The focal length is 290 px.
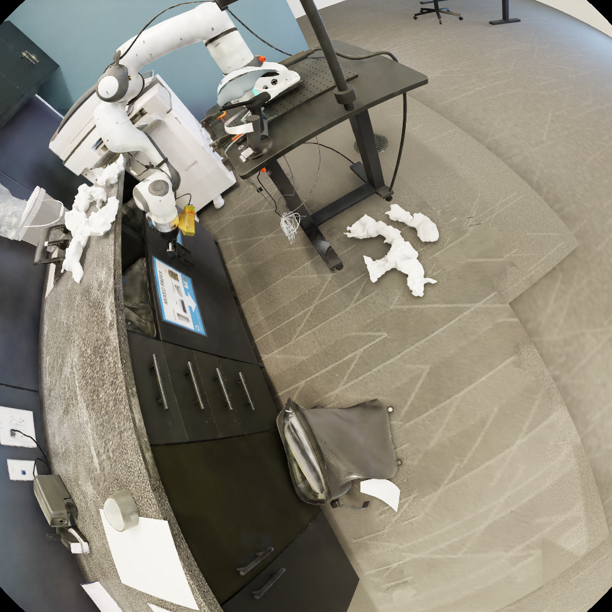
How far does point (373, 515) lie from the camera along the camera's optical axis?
3.250 feet

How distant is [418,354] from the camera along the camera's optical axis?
3.765 ft

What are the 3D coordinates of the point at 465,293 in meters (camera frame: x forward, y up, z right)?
(1.140, 0.055, 0.713)

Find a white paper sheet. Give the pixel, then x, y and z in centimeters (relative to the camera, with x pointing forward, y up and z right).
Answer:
(155,574), at (36.6, -59.0, -33.0)

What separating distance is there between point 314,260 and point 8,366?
149.7cm

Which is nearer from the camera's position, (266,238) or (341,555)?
(341,555)

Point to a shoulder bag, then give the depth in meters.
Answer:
[339, 438], 1.038 meters

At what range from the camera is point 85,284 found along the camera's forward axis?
744mm

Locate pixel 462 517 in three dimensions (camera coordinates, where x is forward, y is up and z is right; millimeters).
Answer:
(851, -896, 665)

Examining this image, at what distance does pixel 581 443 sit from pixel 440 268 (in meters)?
1.103

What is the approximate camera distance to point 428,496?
941mm

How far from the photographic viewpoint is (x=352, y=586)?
0.742 metres

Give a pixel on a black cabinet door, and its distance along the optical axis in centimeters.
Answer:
[195,303], 107.0 centimeters

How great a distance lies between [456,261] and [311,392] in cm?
90.4

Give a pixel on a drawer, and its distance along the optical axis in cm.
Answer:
(176, 357), 79.3 cm

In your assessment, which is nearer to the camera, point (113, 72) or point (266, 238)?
point (113, 72)

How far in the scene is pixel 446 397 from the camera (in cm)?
105.3

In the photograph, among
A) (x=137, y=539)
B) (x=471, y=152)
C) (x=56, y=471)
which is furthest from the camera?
(x=471, y=152)

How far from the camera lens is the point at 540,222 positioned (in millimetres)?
1075

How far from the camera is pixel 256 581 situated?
0.469 meters

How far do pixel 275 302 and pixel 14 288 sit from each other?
4.295 ft

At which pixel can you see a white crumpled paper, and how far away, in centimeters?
(98, 222), 73.2 centimeters
